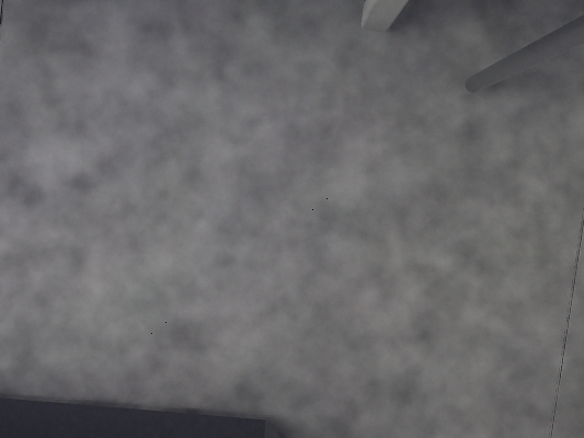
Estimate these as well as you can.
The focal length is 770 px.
Tell me the distance from the viewpoint to the spot at pixel 487,287.
Answer:
103.5 centimeters
How far from the camera would you say the spot at pixel 114,355 is?
Answer:
103.6 centimeters
Work out how far the spot at pixel 212,176 is from the camera's viewpoint.
Answer:
102.4 centimeters
Please report the distance between the lens and the spot at pixel 77,299.
Answer:
103.1 centimeters
